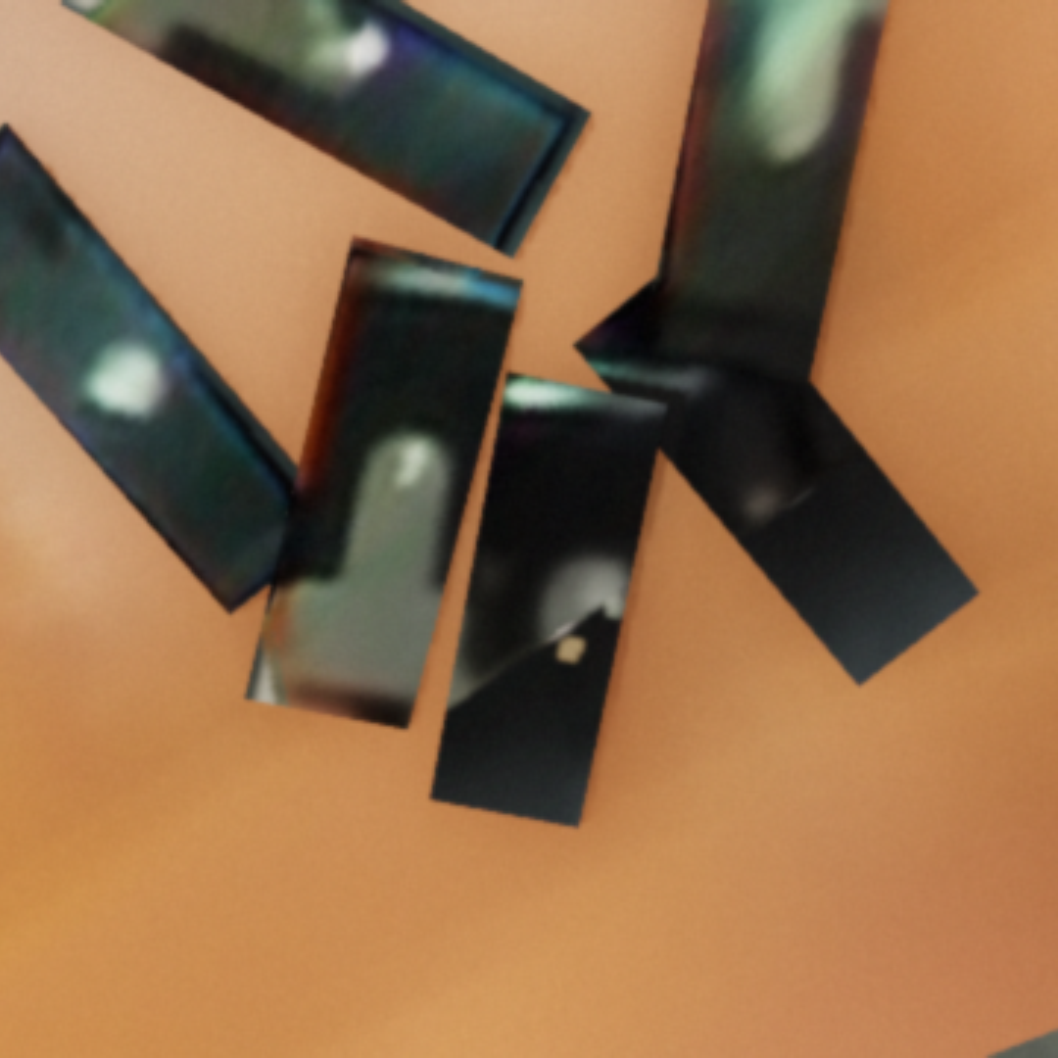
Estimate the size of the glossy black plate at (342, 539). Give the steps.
Real size ≈ 6.3 cm
Edge pixels: (324, 713), (437, 259)
Apparent size = √((437 - 324)² + (713 - 259)²) = 468 px
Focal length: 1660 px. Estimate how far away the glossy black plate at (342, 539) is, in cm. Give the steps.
Distance = focal length × real size / apparent size = 1660 × 6.3 / 468 = 22.3 cm
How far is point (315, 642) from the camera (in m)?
0.221
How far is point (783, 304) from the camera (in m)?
0.213
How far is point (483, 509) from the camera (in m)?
0.218
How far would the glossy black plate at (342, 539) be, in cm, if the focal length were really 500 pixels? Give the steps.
Distance = focal length × real size / apparent size = 500 × 6.3 / 468 = 6.7 cm
